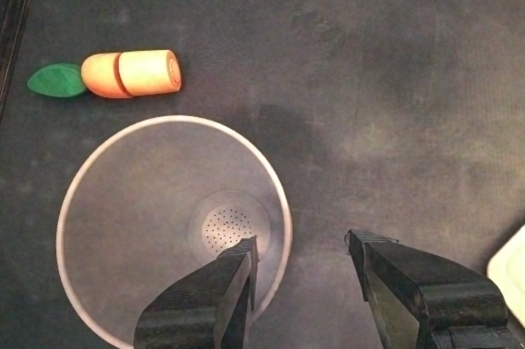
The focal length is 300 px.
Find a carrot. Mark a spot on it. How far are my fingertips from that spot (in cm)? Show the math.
Where the fingertips would meet: pixel (301, 237), depth: about 15.3 cm
Carrot: pixel (113, 69), depth: about 24.9 cm
Forward = object depth - fingertip depth = 24.9 - 15.3 = 9.6 cm
Right of the fingertips: about -15.3 cm
Down from the fingertips: about -12.7 cm
Straight-line distance = sqrt(forward^2 + right^2 + down^2) = sqrt(9.6^2 + (-15.3)^2 + (-12.7)^2) = 22.1 cm
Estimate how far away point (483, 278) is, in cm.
7.9
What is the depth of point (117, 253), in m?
0.196
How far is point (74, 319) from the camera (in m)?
0.264
